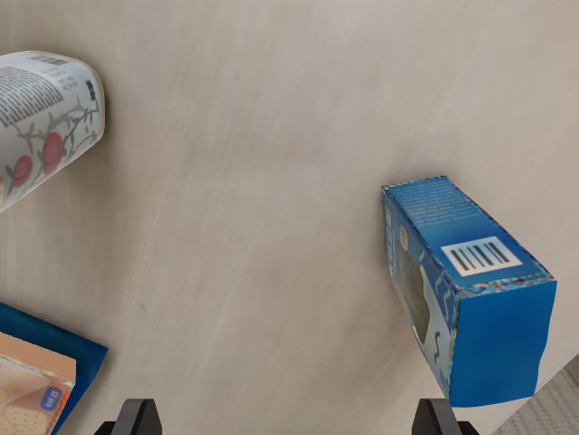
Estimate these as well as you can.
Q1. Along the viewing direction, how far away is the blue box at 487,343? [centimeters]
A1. 19.8 centimeters

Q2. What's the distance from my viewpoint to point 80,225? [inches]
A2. 12.5 inches

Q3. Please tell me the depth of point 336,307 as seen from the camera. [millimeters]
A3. 367 millimeters

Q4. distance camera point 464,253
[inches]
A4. 8.3 inches

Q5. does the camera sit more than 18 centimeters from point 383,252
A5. Yes

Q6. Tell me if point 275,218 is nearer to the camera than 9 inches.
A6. No

